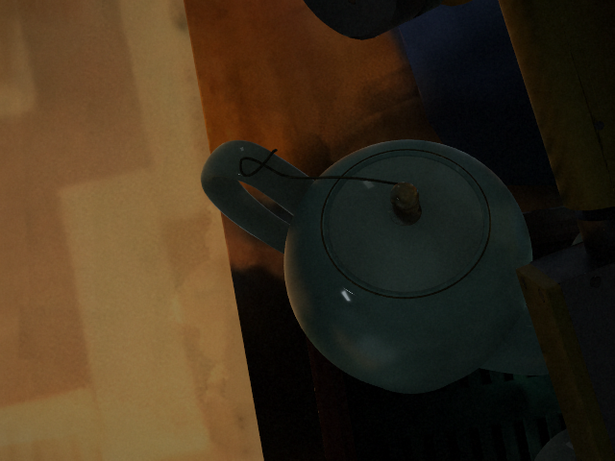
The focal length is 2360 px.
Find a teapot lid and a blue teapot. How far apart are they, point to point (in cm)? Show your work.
Teapot lid: pixel (367, 235), depth ≈ 99.2 cm
Blue teapot: pixel (371, 332), depth ≈ 99.2 cm
Difference in the image plane ≈ 4.1 cm
Depth difference = 99.2 − 99.2 = 0.0 cm
Total distance = √(difference in the image plane² + depth difference²) = √(4.1² + 0.0²) = 4.1 cm
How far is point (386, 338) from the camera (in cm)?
99.1
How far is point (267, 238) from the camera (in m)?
1.079
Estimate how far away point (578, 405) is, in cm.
88.4
